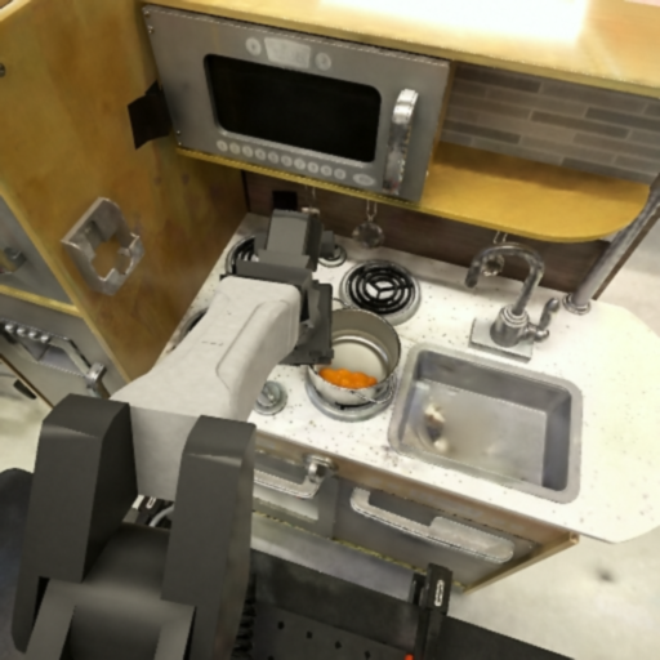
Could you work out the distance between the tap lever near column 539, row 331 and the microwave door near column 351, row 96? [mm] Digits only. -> 425
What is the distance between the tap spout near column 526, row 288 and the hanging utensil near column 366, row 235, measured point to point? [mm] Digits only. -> 256
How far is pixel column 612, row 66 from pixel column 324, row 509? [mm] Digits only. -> 779
